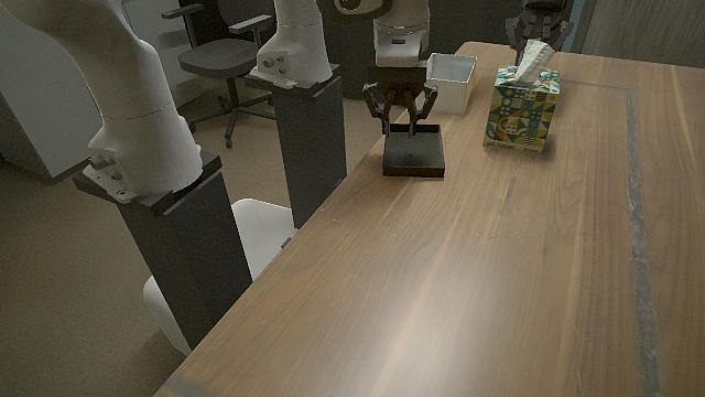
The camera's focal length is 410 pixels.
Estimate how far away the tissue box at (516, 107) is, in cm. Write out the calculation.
Real size ≈ 10.9 cm
Edge pixels: (491, 102), (552, 115)
Apparent size = √((552 − 491)² + (115 − 102)²) = 62 px
Distance from the camera = focal length × real size / apparent size = 410 × 10.9 / 62 = 72.1 cm
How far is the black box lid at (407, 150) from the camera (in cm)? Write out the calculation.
Real size ≈ 11.7 cm
Edge pixels: (383, 150), (442, 150)
Apparent size = 442 − 383 = 59 px
Distance from the camera = focal length × real size / apparent size = 410 × 11.7 / 59 = 81.3 cm
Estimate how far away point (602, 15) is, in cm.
208.5
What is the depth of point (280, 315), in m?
0.528
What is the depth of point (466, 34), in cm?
239.5
